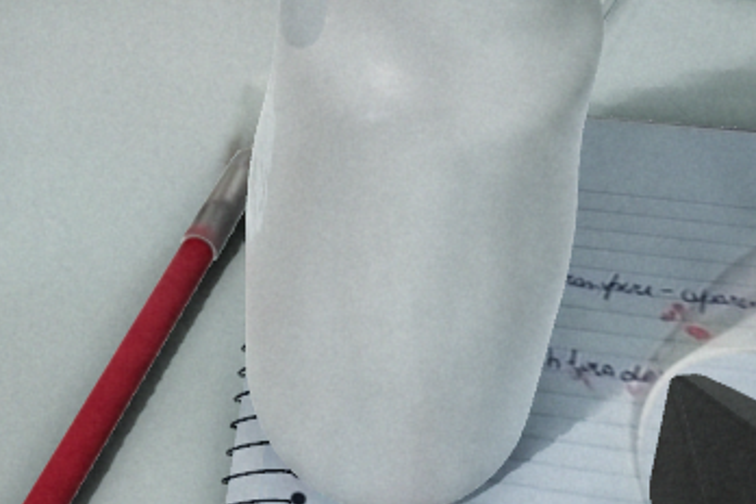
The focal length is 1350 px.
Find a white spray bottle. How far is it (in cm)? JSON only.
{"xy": [455, 272], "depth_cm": 26.6}
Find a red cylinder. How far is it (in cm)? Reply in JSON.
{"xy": [140, 335], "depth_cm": 36.3}
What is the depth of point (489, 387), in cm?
29.3
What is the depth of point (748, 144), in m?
0.407
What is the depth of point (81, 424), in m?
0.345
